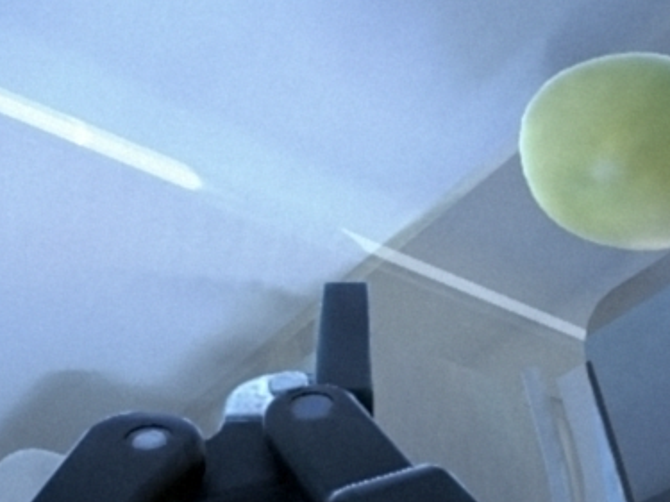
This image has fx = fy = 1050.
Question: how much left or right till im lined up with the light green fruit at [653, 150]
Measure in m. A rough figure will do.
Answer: 0.02 metres right

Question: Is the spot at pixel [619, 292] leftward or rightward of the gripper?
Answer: right

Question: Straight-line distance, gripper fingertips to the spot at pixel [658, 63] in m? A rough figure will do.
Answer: 0.05 metres

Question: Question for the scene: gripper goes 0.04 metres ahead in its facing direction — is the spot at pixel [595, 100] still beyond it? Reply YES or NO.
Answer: NO

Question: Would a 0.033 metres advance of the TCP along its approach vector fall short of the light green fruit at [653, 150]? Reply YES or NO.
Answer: NO

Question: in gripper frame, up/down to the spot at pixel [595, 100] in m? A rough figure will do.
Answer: 0.03 metres up

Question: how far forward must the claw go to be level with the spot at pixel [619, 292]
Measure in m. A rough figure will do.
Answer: 0.40 metres

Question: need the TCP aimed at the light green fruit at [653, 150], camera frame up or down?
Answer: up

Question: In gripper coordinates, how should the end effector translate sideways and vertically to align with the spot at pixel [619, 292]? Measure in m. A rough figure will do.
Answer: 0.13 metres right, 0.16 metres down

